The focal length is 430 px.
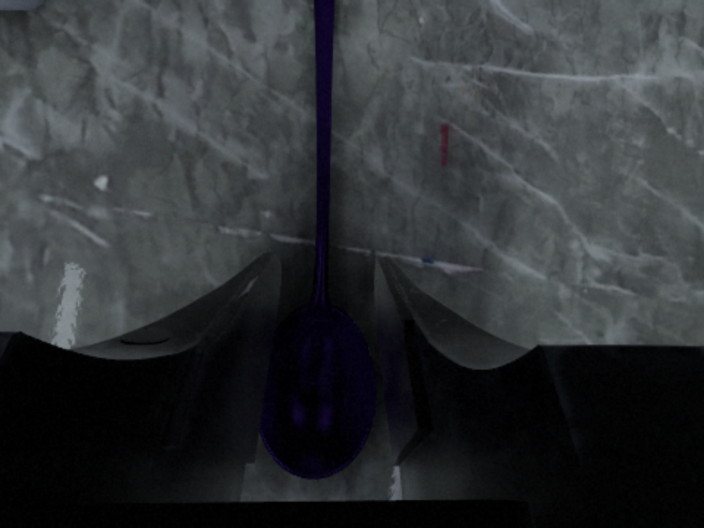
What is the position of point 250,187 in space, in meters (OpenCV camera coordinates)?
(-0.039, -0.029, 0.162)

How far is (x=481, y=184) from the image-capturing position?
167 mm

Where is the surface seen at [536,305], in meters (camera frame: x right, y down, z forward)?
(0.073, 0.017, 0.169)

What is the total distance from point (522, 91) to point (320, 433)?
15.4 centimetres

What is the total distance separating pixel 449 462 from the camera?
65 millimetres

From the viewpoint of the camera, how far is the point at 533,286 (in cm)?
16.9

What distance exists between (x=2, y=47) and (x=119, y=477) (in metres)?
0.179

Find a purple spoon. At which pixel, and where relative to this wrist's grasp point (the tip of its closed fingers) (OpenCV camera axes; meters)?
(327, 434), offset (0.001, 0.068, 0.018)

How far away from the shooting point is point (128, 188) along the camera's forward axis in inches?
6.26

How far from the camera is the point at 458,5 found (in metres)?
0.167

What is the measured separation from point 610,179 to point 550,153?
2.7 cm

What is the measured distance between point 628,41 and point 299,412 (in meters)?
0.196

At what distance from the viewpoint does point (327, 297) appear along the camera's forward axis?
0.499 feet

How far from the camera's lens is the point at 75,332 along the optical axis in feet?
0.518

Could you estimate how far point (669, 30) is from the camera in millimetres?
172
